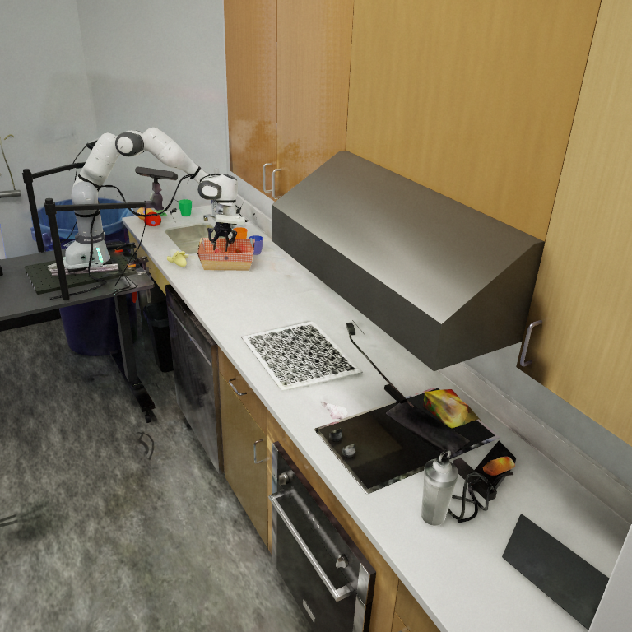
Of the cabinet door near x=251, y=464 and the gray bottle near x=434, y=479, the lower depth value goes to the gray bottle.
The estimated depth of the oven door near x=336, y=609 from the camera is 6.2 feet.
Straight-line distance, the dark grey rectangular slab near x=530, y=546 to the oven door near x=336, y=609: 2.2 feet.
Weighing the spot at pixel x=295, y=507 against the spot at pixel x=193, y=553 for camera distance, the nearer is the spot at pixel x=295, y=507.
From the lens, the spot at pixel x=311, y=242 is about 5.2 feet away.
